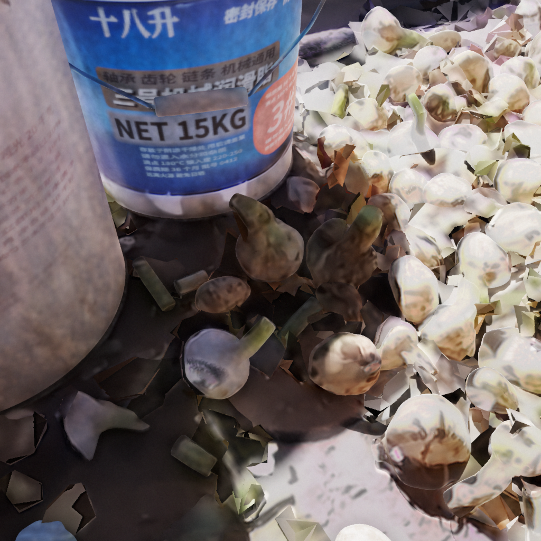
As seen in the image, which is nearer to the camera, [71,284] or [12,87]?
[12,87]

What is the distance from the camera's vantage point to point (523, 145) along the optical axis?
519 mm

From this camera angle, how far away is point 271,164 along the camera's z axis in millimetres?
564

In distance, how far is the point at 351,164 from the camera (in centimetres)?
57.0

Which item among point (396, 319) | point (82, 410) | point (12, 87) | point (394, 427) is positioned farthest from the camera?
point (396, 319)

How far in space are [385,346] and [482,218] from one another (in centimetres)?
16.9

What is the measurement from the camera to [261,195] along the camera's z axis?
0.582 m

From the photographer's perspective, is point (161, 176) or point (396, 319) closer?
point (396, 319)

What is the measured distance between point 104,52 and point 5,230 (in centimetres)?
18.7

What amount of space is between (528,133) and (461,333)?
25.9 centimetres

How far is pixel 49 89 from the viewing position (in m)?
0.326

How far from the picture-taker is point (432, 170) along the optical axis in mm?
567

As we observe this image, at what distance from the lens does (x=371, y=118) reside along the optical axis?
0.648 m

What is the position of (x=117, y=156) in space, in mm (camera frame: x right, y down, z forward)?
(-151, -113, 515)

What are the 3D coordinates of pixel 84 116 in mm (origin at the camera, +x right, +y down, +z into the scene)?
(-178, -148, 501)

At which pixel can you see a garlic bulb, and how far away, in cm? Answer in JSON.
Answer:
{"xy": [262, 254], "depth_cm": 47.9}

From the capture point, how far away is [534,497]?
32.3 cm

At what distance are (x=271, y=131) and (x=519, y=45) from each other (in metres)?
0.490

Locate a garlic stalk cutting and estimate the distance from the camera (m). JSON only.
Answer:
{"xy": [156, 284], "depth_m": 0.492}
